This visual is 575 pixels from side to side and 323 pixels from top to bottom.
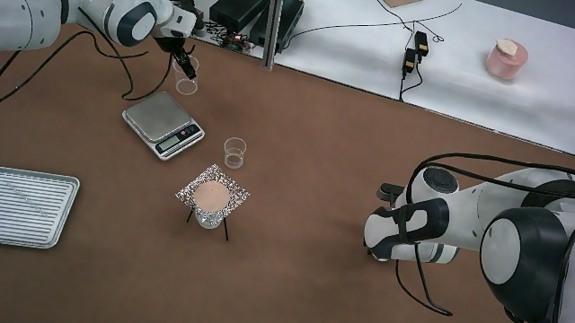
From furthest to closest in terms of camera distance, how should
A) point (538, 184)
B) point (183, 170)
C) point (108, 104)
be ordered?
1. point (108, 104)
2. point (183, 170)
3. point (538, 184)

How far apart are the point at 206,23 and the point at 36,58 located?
545 mm

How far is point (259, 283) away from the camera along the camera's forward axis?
1050 mm

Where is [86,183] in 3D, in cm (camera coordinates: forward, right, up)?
(112.6, -51.3, -5.6)

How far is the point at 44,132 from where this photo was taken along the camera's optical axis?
1.190 m

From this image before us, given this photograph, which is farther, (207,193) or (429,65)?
(429,65)

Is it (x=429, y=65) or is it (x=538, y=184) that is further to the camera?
(x=429, y=65)

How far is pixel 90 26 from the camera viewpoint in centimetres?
101.7

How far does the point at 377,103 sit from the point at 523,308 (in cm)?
107.2

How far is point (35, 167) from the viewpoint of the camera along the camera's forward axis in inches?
44.43

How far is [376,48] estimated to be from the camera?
1610mm

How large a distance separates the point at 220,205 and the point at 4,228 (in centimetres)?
51.1

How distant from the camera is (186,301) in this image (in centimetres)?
100.1

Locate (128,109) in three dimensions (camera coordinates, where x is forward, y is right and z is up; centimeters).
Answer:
(123.0, -44.3, 14.7)

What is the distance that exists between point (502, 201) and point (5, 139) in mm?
1185

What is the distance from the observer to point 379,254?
817 mm

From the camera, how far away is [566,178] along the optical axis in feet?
1.693
